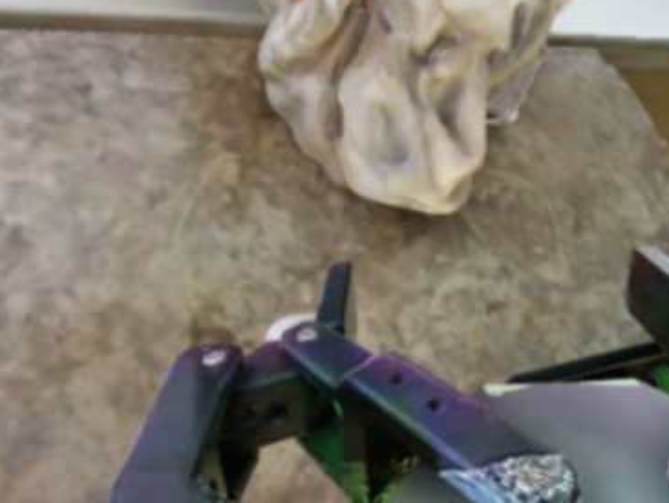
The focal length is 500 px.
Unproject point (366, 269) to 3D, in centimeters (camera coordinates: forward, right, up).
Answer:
(27.8, 1.9, -0.9)

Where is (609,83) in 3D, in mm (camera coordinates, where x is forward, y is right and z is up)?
(343, 207, 126)

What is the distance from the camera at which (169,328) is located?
0.841 ft

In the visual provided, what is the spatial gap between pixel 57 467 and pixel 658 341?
23.9 cm

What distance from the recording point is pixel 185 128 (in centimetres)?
28.1

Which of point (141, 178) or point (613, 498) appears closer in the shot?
point (613, 498)

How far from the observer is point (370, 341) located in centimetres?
26.9

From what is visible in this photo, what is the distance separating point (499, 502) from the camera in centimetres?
6.4

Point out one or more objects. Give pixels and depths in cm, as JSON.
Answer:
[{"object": "crumpled white cloth", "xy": [412, 41], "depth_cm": 22.4}]

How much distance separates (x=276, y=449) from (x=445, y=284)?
4.75 inches

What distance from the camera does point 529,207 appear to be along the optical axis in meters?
0.30

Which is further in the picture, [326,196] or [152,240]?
[326,196]

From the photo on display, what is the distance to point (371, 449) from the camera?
92 mm

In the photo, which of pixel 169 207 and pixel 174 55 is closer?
pixel 169 207

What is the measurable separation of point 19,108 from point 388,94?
187 mm

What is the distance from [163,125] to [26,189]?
6.9cm

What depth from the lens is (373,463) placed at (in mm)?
94

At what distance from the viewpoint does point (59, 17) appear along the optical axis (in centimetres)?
34.4
